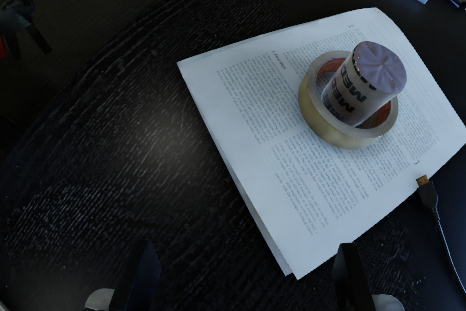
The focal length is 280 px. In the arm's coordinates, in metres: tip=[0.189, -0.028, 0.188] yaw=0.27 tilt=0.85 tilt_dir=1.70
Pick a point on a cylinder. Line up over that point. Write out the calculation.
Cylinder: at (364, 95)
Spot straight below the gripper: (231, 240)
Offset right in the image: about 0.095 m
Offset up in the image: about 0.106 m
Image right, in the arm's axes = (cos(yaw), sin(yaw)) = (cos(0.27), sin(0.27)) = (0.964, 0.267)
Image up, in the arm's axes = (-sin(yaw), cos(yaw)) = (-0.267, 0.964)
Move = offset right * image right + offset up * image up = 0.095 * (0.964, 0.267) + 0.106 * (-0.267, 0.964) = (0.063, 0.128) m
New position = tip + move = (0.189, -0.028) + (0.063, 0.128) = (0.252, 0.100) m
Length of the move = sqrt(0.063^2 + 0.128^2) = 0.143 m
Already lined up (within 0.02 m)? 0.143 >= 0.02, so no
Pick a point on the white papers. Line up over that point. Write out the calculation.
White papers: at (304, 186)
Spot straight below the gripper: (231, 240)
Offset right in the image: about 0.060 m
Offset up in the image: about 0.046 m
Image right, in the arm's axes = (cos(yaw), sin(yaw)) = (cos(0.27), sin(0.27)) = (0.964, 0.267)
Image up, in the arm's axes = (-sin(yaw), cos(yaw)) = (-0.267, 0.964)
Move = offset right * image right + offset up * image up = 0.060 * (0.964, 0.267) + 0.046 * (-0.267, 0.964) = (0.046, 0.060) m
New position = tip + move = (0.189, -0.028) + (0.046, 0.060) = (0.235, 0.032) m
Length of the move = sqrt(0.046^2 + 0.060^2) = 0.076 m
Already lined up (within 0.02 m)? 0.076 >= 0.02, so no
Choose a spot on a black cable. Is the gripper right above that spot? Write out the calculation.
Black cable: at (424, 193)
Spot straight below the gripper: (231, 240)
Offset right in the image: about 0.188 m
Offset up in the image: about 0.037 m
Image right, in the arm's axes = (cos(yaw), sin(yaw)) = (cos(0.27), sin(0.27)) = (0.964, 0.267)
Image up, in the arm's axes = (-sin(yaw), cos(yaw)) = (-0.267, 0.964)
Move = offset right * image right + offset up * image up = 0.188 * (0.964, 0.267) + 0.037 * (-0.267, 0.964) = (0.171, 0.086) m
New position = tip + move = (0.189, -0.028) + (0.171, 0.086) = (0.360, 0.058) m
Length of the move = sqrt(0.171^2 + 0.086^2) = 0.191 m
Lined up (within 0.02 m)? 0.191 >= 0.02, so no
